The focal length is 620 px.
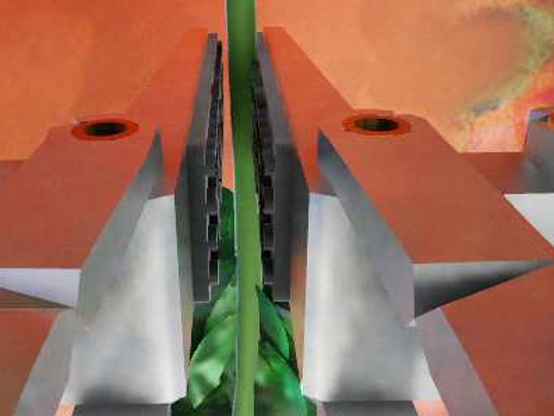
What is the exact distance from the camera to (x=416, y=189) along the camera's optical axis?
0.042 metres

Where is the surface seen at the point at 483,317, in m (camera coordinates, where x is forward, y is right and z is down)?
(0.029, 0.009, 0.005)

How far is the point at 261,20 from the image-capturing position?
0.203m

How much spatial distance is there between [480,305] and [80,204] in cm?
2.5

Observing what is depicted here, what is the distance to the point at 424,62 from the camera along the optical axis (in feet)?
0.685

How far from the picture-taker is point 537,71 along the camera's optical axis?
21.0cm

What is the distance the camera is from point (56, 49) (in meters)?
0.209

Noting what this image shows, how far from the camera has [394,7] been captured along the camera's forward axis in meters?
0.201

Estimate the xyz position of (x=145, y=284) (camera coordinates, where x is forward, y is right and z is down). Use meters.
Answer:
(0.054, -0.012, 0.007)

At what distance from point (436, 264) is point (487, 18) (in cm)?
19.0

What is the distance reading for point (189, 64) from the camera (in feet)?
0.320

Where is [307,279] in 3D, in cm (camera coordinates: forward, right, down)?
(5.6, 0.3, 0.6)

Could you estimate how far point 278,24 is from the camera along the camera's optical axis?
0.204 m

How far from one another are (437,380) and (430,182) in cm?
1.7

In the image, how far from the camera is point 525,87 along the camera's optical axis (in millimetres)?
212

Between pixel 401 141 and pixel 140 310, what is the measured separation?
0.027 m
